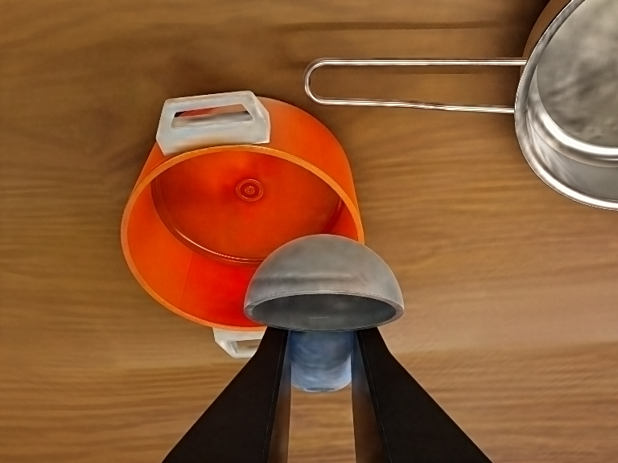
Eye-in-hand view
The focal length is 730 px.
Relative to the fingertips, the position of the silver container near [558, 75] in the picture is higher.
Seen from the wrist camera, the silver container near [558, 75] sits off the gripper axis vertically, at 48 mm up.
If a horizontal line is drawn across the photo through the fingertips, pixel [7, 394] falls below it.
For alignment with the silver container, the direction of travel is right.
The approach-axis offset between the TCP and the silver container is 83 mm.
